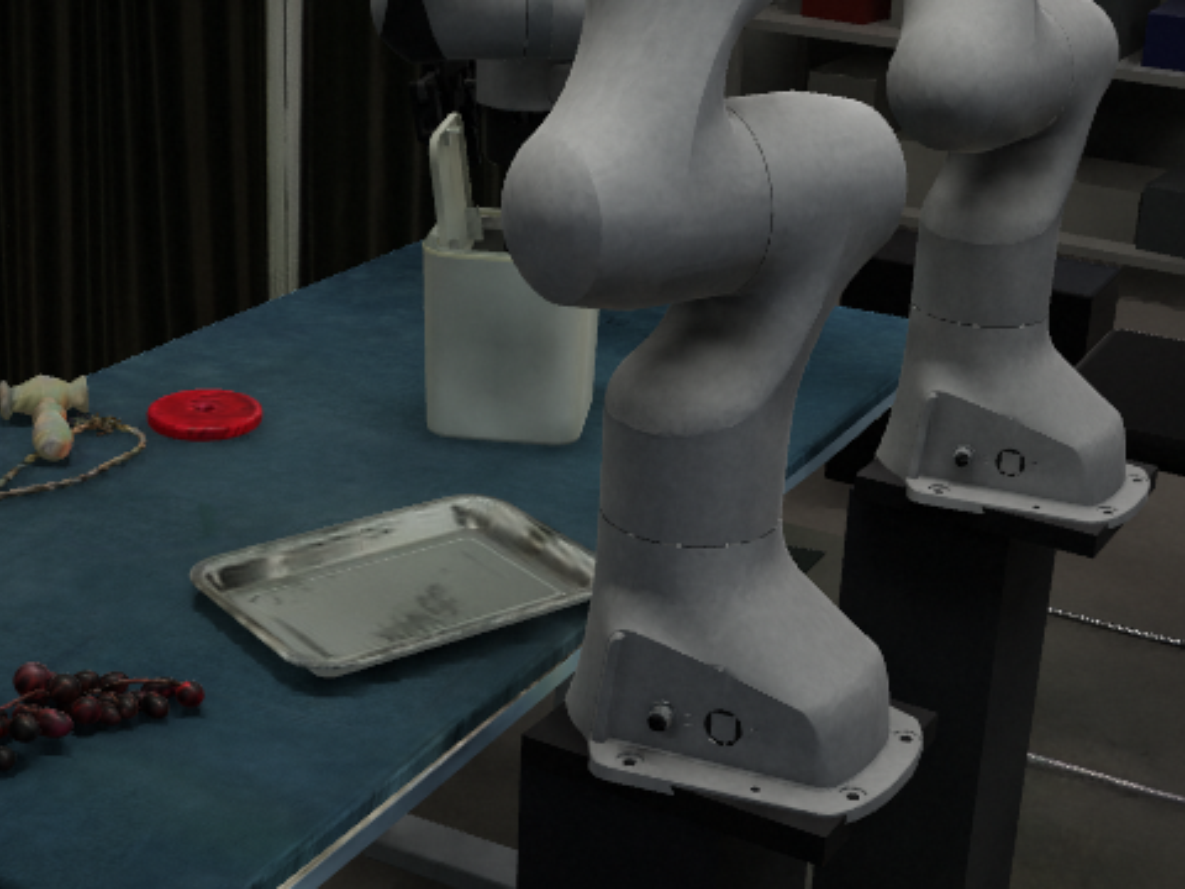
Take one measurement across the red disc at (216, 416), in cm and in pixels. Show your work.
True size ≈ 9.3 cm
Endpoints: (148, 416), (261, 416)
Apparent size = 261 − 148 = 113 px
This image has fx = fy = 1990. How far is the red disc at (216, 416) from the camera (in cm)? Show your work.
Depth = focal length × true size / apparent size = 1990 × 9.3 / 113 = 163.8 cm
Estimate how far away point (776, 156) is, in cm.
108.8
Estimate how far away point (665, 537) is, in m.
1.147
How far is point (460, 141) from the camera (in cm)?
172.0
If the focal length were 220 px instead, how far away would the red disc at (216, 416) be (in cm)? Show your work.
Depth = focal length × true size / apparent size = 220 × 9.3 / 113 = 18.1 cm
